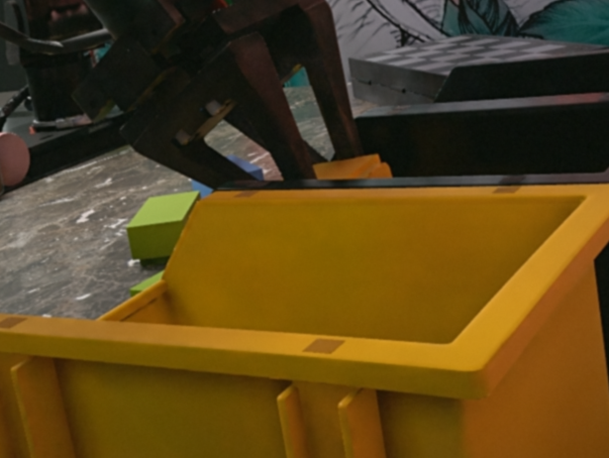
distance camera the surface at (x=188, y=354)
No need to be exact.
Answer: 22cm
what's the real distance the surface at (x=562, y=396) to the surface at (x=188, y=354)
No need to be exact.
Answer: 10cm
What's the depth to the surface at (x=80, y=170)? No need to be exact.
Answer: 87cm
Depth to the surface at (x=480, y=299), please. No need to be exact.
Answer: 31cm
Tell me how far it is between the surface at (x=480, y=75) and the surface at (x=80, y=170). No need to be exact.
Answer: 43cm
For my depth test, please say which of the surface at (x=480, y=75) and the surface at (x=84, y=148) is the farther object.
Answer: the surface at (x=84, y=148)
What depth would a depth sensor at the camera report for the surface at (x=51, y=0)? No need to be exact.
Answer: 87cm
